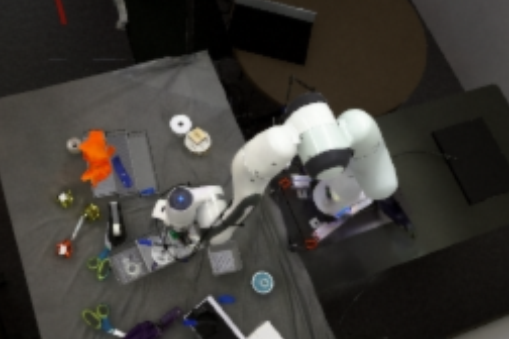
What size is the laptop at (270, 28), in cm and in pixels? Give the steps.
Actual size ≈ 35.3 cm
Edge pixels: (230, 19), (308, 38)
Size in pixels = √((308 - 230)² + (38 - 19)²) = 80 px
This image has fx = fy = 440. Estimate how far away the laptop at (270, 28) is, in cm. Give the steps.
Depth = focal length · actual size / size in pixels = 440 · 35.3 / 80 = 194.1 cm
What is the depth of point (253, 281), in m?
1.55
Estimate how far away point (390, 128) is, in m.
1.83
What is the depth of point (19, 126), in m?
1.67
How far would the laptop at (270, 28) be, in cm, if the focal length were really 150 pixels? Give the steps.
Depth = focal length · actual size / size in pixels = 150 · 35.3 / 80 = 66.2 cm
